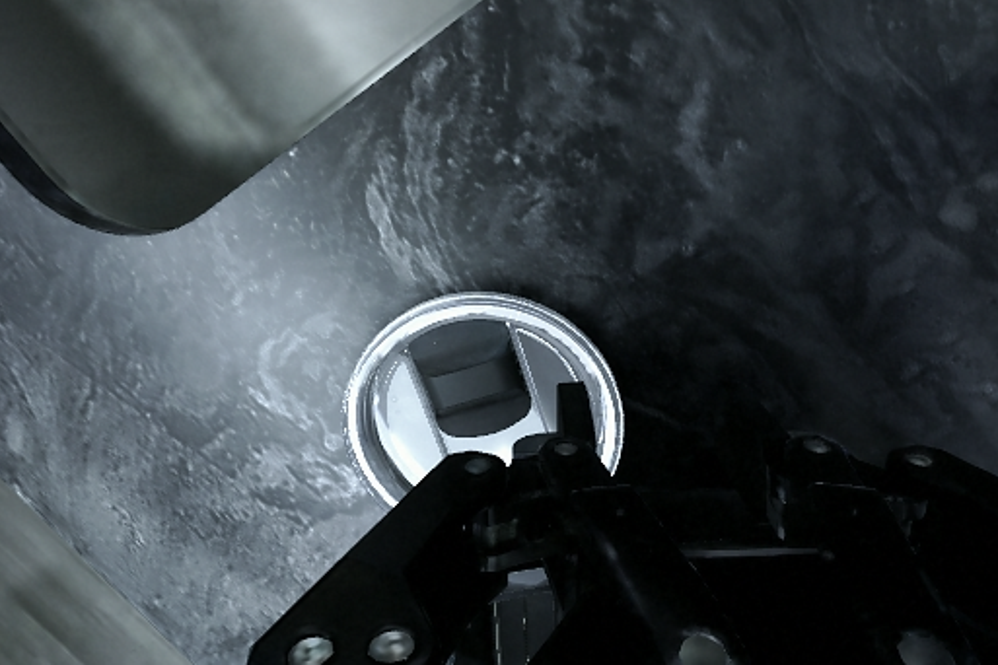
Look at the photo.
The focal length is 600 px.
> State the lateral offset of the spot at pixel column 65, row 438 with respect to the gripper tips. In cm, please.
19.9 cm left
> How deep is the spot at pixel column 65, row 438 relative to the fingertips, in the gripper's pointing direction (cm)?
approx. 3.5 cm
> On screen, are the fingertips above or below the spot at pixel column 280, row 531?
above
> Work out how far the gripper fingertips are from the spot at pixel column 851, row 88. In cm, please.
approx. 11.3 cm
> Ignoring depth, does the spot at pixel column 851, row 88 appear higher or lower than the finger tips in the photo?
higher
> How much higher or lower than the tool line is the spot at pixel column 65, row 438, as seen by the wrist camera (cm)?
2.5 cm down
